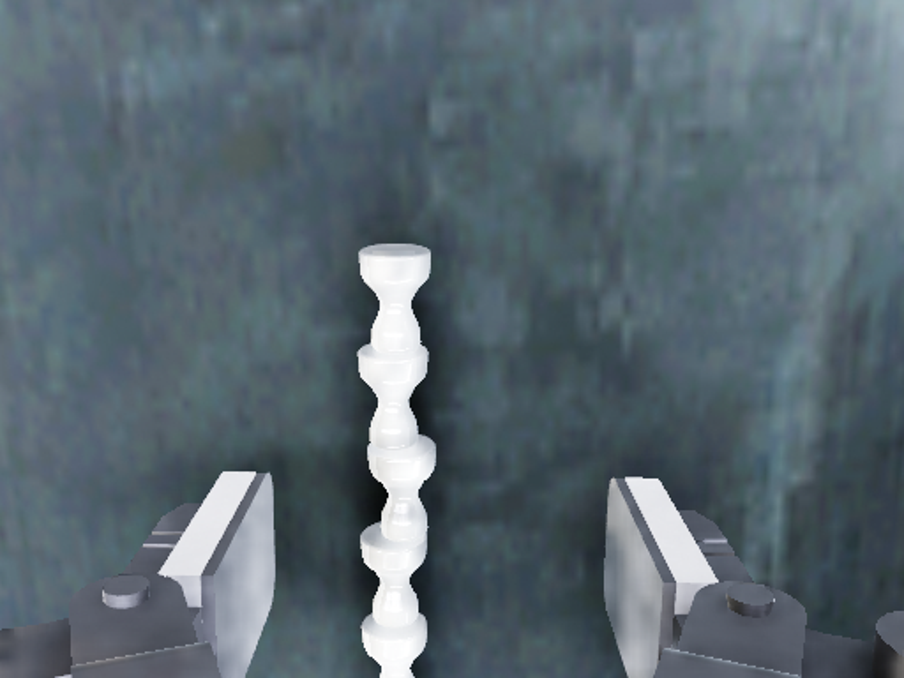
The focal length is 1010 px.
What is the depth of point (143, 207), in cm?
15.9
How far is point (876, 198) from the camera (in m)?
0.16
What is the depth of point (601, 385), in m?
0.17
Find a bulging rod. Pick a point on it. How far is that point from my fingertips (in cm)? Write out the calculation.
Where the fingertips would meet: pixel (440, 543), depth ≈ 15.4 cm
Bulging rod: pixel (387, 624), depth ≈ 16.9 cm
Ahead = object depth − fingertip depth = 16.9 − 15.4 = 1.5 cm
Right of the fingertips ≈ -0.9 cm
Down from the fingertips ≈ 1.6 cm
Total distance = √(ahead² + right² + down²) = √(1.5² + (-0.9)² + 1.6²) = 2.4 cm
